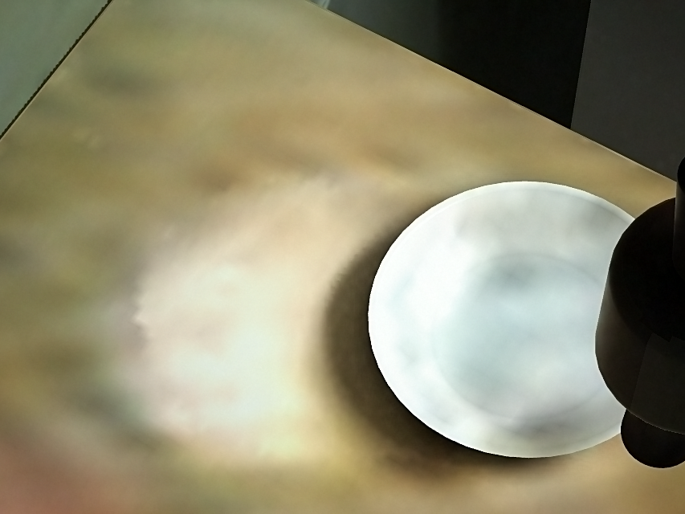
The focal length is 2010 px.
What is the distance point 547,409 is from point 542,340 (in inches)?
0.94

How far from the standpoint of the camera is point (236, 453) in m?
0.626

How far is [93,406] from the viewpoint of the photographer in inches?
24.97

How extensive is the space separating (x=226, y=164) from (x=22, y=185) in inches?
2.70

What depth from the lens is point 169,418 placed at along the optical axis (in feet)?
2.073

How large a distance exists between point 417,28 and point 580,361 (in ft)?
1.490

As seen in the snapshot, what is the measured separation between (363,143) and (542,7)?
0.624 metres

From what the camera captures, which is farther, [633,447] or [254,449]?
[254,449]

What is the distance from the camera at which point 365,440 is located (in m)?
0.627

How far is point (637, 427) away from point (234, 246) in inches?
12.66

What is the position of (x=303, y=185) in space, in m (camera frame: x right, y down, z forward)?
(-0.013, -0.024, 0.671)

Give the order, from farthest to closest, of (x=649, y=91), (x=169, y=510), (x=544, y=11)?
(x=544, y=11) → (x=649, y=91) → (x=169, y=510)

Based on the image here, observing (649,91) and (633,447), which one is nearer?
(633,447)

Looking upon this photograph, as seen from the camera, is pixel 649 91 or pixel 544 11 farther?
pixel 544 11

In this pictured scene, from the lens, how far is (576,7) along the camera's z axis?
1.364 m

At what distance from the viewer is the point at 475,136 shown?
678 mm

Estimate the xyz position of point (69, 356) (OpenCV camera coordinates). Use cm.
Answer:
(-8.7, 3.2, 64.3)

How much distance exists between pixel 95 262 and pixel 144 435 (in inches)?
2.54

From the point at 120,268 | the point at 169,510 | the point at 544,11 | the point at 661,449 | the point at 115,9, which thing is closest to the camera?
the point at 661,449

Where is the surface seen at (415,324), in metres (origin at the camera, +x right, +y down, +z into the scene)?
(0.023, 0.021, 0.635)

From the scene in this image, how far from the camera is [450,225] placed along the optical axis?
64.5cm

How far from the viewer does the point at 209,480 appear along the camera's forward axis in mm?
622

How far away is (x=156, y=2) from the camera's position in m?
0.707
